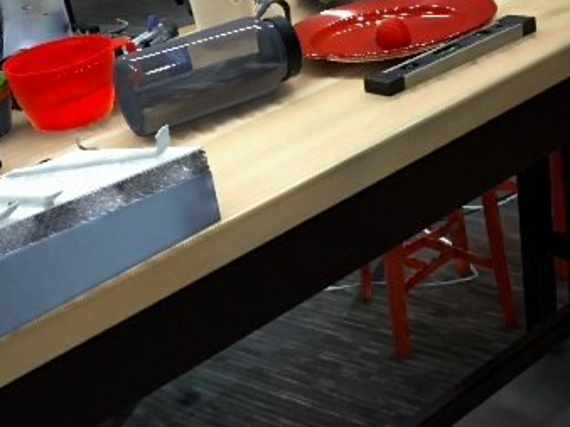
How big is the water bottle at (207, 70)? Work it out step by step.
True size ≈ 19.4 cm
Edges: (118, 101), (285, 45)
Size in pixels = sqrt((285 - 118)^2 + (101 - 45)^2) = 176 px
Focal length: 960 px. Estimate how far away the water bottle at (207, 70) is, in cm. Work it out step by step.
Depth = focal length * true size / size in pixels = 960 * 19.4 / 176 = 105.8 cm
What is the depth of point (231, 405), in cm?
222.7
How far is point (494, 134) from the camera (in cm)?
100.3
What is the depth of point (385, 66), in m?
1.096
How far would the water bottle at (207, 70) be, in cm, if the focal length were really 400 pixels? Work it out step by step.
Depth = focal length * true size / size in pixels = 400 * 19.4 / 176 = 44.1 cm
